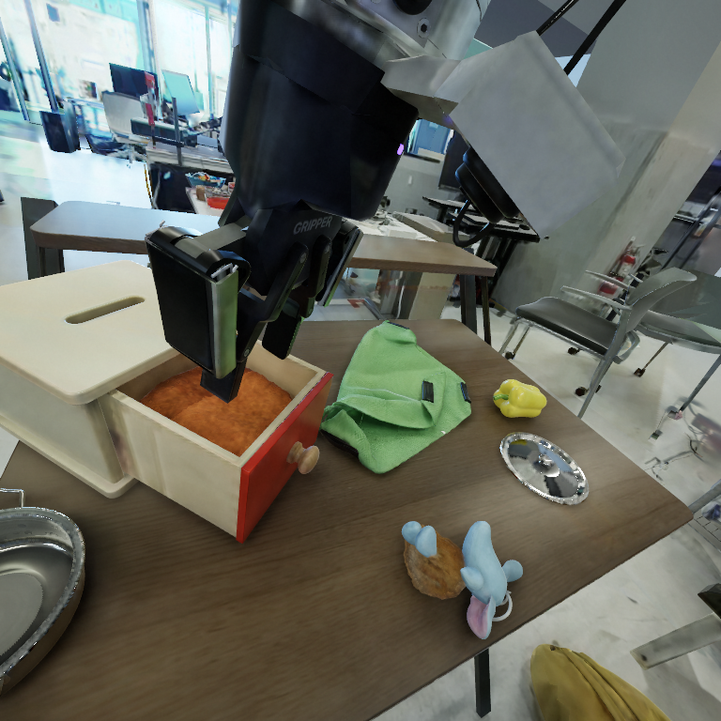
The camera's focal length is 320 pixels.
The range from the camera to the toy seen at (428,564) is twenty-two centimetres.
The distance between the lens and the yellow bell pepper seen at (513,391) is forty-one centimetres.
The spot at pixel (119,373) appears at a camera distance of twenty centimetres.
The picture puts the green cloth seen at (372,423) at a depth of thirty-seven centimetres.
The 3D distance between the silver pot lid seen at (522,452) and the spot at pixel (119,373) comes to forty centimetres.
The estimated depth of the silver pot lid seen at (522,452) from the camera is thirty-eight centimetres.
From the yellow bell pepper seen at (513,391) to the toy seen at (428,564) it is twenty-six centimetres.
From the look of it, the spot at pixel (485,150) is seven centimetres from the camera.
